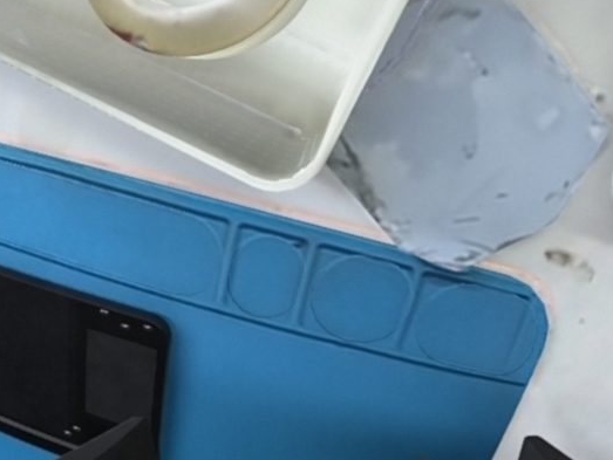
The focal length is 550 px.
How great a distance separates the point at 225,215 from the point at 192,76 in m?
0.042

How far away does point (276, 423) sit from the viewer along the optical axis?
181 mm

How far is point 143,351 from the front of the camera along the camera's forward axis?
6.92 inches

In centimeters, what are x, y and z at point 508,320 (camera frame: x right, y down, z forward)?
(6.3, 2.8, 16.3)

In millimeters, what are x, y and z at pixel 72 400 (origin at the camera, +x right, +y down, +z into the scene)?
(-88, 63, 187)

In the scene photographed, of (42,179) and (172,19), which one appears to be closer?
(172,19)

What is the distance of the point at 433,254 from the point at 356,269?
0.91 inches

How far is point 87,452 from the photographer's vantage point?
0.083 m

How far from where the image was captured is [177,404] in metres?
0.183

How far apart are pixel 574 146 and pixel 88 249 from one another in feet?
0.505

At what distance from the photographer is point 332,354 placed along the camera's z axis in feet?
0.562

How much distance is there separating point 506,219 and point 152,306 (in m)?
0.113

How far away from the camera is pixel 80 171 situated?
164 mm

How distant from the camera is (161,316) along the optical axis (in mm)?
174

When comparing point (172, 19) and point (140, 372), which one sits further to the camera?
point (140, 372)

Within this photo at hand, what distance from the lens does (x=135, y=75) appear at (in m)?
0.142
